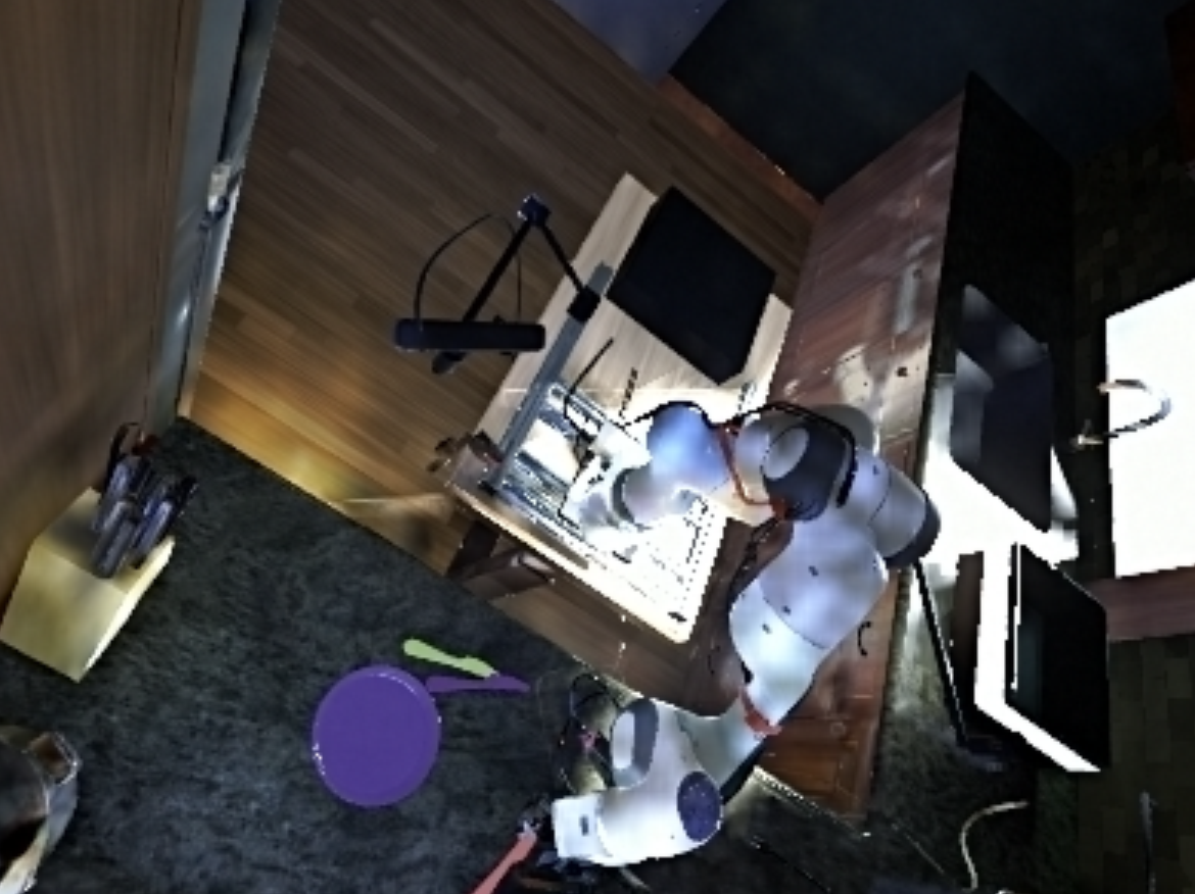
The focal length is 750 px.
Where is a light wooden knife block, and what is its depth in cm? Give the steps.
Pixel: (87, 607)
Edges: (28, 553), (128, 613)
Span in pixels = √((128 − 28)² + (613 − 553)²) = 117 px
True span ≈ 13.5 cm
Depth = focal length × true span / span in pixels = 750 × 13.5 / 117 = 86.5 cm
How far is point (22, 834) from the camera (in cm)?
61.1
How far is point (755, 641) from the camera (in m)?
0.827
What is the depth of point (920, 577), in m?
1.330
